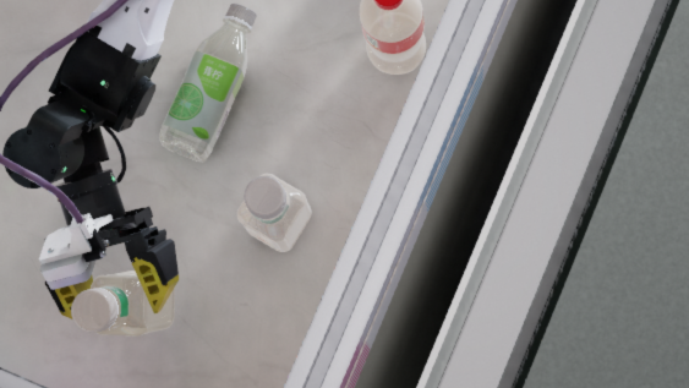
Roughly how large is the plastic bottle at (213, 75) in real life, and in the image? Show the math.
Physical span ≈ 15.3 cm
Opposite edges: (179, 154), (239, 19)
Apparent span = √((239 - 179)² + (154 - 19)²) = 148 px
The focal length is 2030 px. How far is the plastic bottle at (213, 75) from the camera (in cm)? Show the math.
Distance = focal length · physical span / apparent span = 2030 · 15.3 / 148 = 209.9 cm
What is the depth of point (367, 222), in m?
1.164
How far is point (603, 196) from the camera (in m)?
2.100
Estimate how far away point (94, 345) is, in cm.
208.8
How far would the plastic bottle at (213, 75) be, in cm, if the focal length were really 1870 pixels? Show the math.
Distance = focal length · physical span / apparent span = 1870 · 15.3 / 148 = 193.3 cm
